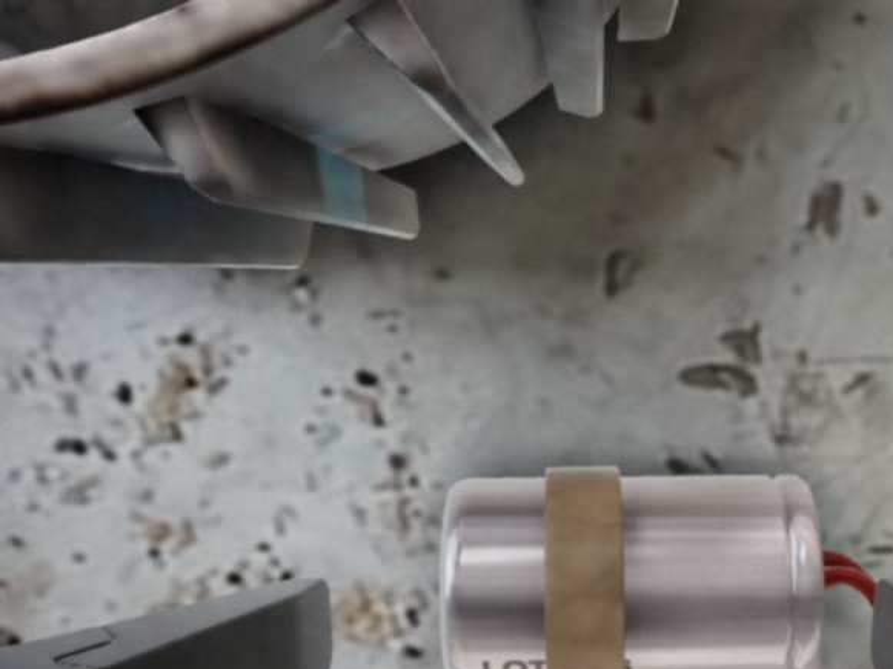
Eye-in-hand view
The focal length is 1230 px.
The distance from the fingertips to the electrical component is 1.4cm.
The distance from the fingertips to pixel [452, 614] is 2.1cm.
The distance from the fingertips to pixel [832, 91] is 8.3cm.
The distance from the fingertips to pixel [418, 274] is 6.0cm.
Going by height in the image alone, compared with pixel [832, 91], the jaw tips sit lower.
